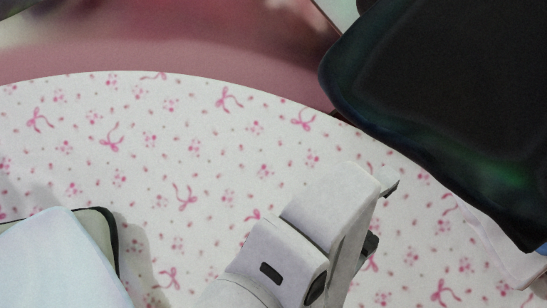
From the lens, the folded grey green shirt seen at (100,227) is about 1.94 m away.
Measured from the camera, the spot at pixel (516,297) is 1.92 m away.
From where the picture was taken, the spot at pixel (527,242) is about 1.69 m away.
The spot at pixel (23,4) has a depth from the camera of 2.15 m.
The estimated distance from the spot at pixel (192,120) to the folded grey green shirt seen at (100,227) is 0.16 m.
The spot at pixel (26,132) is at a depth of 2.05 m.
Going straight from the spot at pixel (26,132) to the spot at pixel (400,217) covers 0.40 m.
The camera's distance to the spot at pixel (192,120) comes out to 2.02 m.
